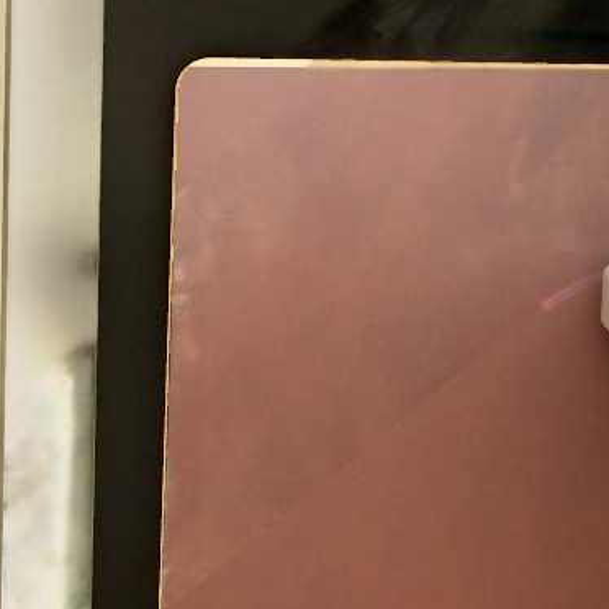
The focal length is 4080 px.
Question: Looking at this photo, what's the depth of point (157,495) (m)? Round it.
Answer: 3.4 m

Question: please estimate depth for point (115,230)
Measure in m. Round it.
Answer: 3.4 m

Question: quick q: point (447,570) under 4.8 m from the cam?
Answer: yes

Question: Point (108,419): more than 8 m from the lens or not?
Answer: no

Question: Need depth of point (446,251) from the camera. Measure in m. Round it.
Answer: 3.4 m

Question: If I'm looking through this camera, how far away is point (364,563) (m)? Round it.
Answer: 3.4 m

